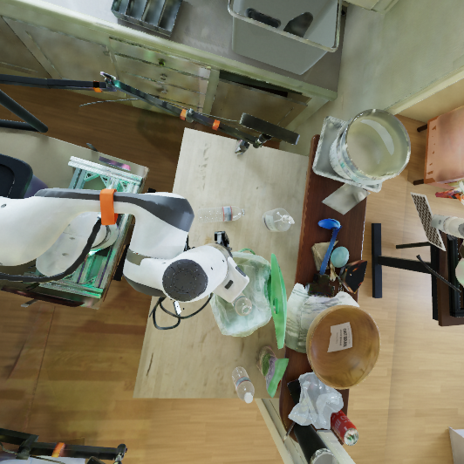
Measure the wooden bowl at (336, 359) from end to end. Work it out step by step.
True size ≈ 28.7 cm
Edge pixels: (343, 304), (343, 388)
Size in the image = 388 − 304 = 84 px
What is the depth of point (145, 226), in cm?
52.4
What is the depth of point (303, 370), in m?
1.140
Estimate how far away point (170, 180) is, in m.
2.067
